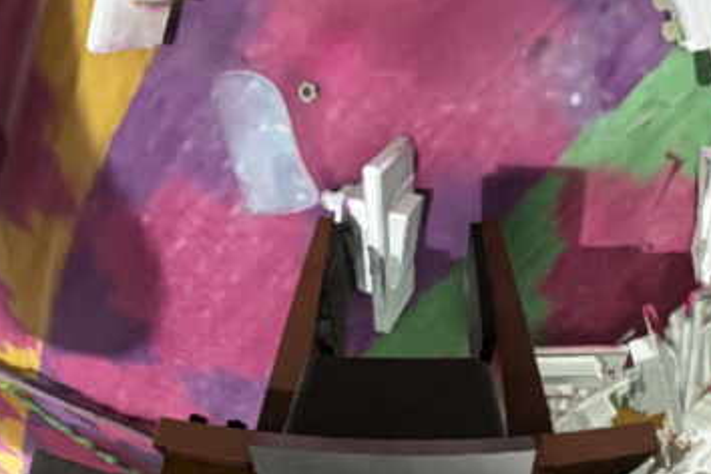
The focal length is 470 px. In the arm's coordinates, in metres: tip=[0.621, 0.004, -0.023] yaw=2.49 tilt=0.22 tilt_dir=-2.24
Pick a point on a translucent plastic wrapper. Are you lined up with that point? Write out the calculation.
Translucent plastic wrapper: at (278, 165)
Spot straight below the gripper: (408, 243)
Error right in the image: about -0.038 m
Error up in the image: about 0.021 m
Image right, in the arm's axes = (cos(yaw), sin(yaw)) = (cos(2.49), sin(2.49)) = (-0.795, 0.606)
Image up, in the arm's axes = (-sin(yaw), cos(yaw)) = (-0.606, -0.795)
Move = error right * image right + error up * image up = -0.038 * (-0.795, 0.606) + 0.021 * (-0.606, -0.795) = (0.017, -0.040) m
Goal = tip + move = (0.621, 0.004) + (0.017, -0.040) = (0.638, -0.036) m
Distance to move = sqrt(0.017^2 + (-0.040)^2) = 0.043 m
Lined up (within 0.02 m)? 0.043 >= 0.02, so no
